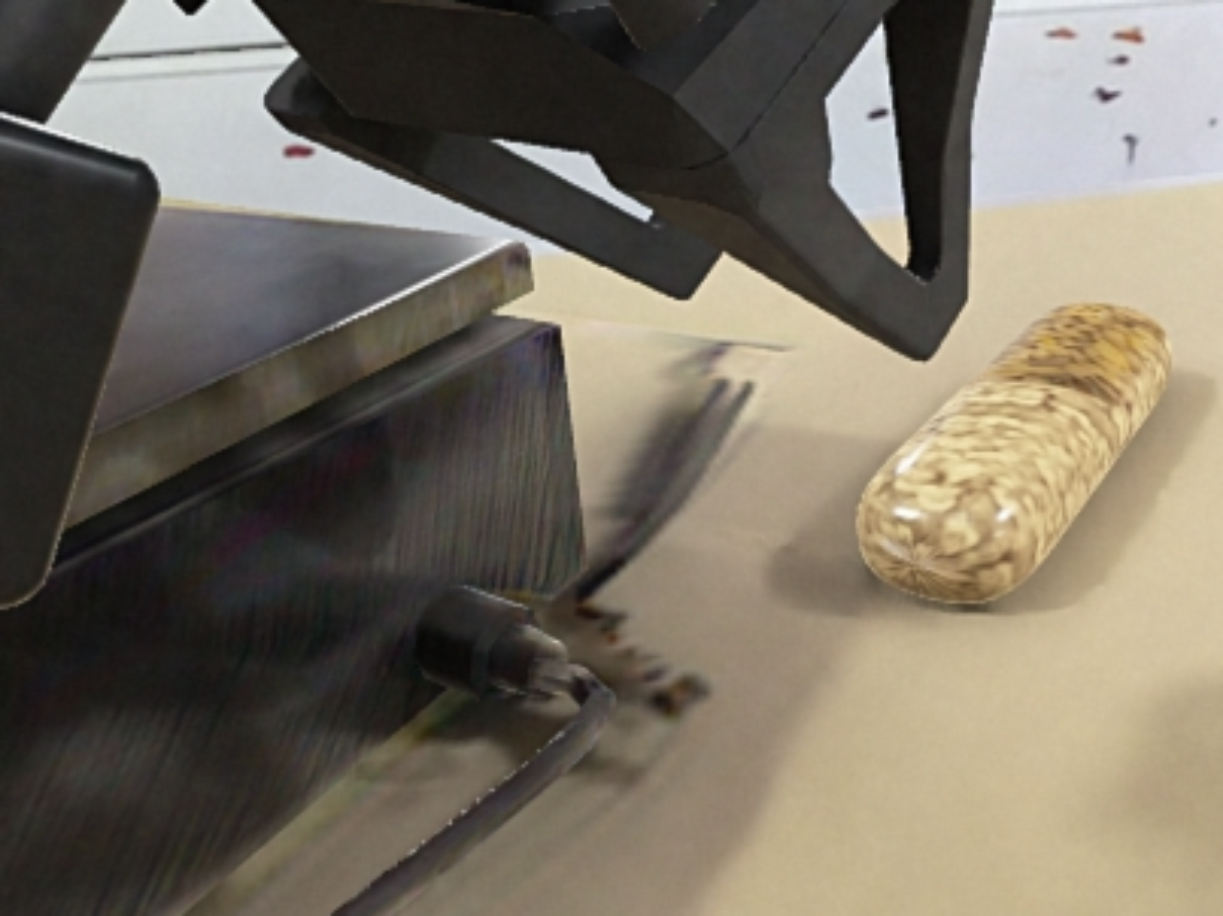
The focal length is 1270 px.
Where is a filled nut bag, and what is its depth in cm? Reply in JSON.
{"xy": [1051, 417], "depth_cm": 34.8}
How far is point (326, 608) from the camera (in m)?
0.248
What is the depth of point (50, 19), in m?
0.115
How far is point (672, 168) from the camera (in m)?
0.129
